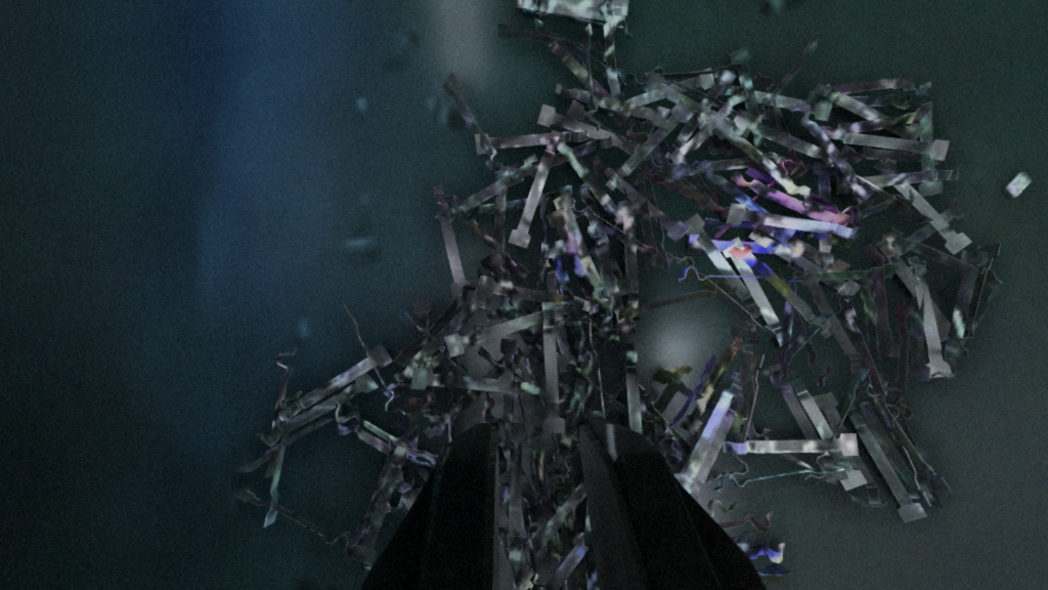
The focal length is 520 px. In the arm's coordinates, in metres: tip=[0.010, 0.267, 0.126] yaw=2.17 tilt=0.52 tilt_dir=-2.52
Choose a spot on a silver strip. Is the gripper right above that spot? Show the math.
Silver strip: at (843, 444)
Spot straight below the gripper: (535, 421)
Gap right in the picture ~ 0.076 m
Gap up in the picture ~ -0.005 m
Picture right, in the arm's axes = (cos(yaw), sin(yaw)) = (cos(2.17), sin(2.17)) = (-0.564, 0.826)
Picture up, in the arm's axes = (-sin(yaw), cos(yaw)) = (-0.826, -0.564)
Move = gap right * picture right + gap up * picture up = 0.076 * (-0.564, 0.826) + (-0.005) * (-0.826, -0.564) = (-0.039, 0.066) m
Goal = tip + move = (0.010, 0.267) + (-0.039, 0.066) = (-0.029, 0.333) m
Distance to move = sqrt((-0.039)**2 + 0.066**2) = 0.077 m
Lined up (within 0.02 m)? 0.077 >= 0.02, so no
